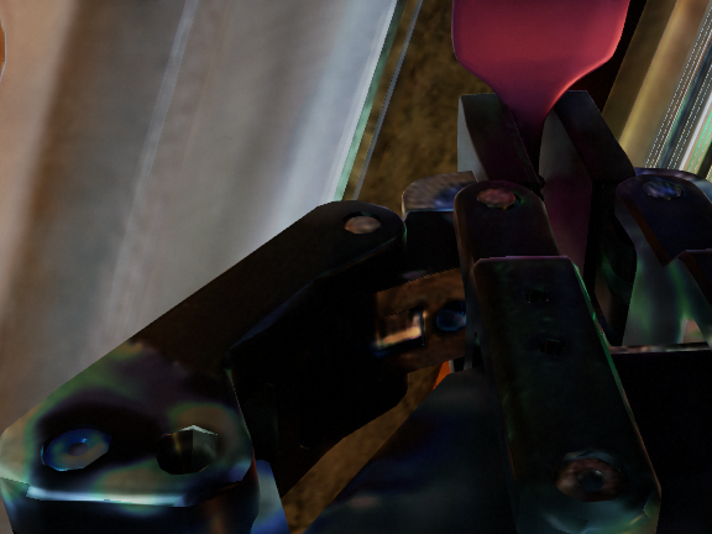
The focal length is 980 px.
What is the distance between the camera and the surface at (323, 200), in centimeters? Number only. 50.5
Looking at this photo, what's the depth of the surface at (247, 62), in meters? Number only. 0.578
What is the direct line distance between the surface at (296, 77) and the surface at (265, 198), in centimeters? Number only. 6.7
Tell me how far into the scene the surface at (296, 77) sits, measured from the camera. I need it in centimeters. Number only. 52.4
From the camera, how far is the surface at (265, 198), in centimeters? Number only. 53.4
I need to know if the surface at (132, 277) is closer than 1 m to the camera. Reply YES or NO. YES
